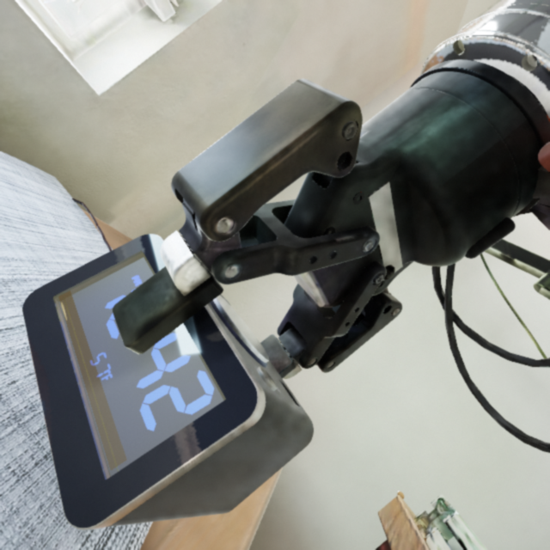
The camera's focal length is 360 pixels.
The black box at <225, 391> is how far from the camera?
Options: 11.3 centimetres | 59.0 centimetres | 34.0 centimetres | 19.7 centimetres
11.3 centimetres
What distance separates the point at <540, 170> from the point at <530, 113>?
Options: 2.2 centimetres | 3.9 centimetres
2.2 centimetres
What depth would a depth sensor at the camera report for the point at <181, 277>?
Options: 18.3 centimetres | 7.5 centimetres | 4.8 centimetres | 11.7 centimetres
11.7 centimetres
Checking: how far is the point at <540, 170> from my camera right now?
Options: 62.4 centimetres | 29.4 centimetres | 13.9 centimetres | 6.5 centimetres
13.9 centimetres
which one is more distant the point at <233, 110> or the point at <548, 344>
Options: the point at <233, 110> | the point at <548, 344>
the point at <548, 344>
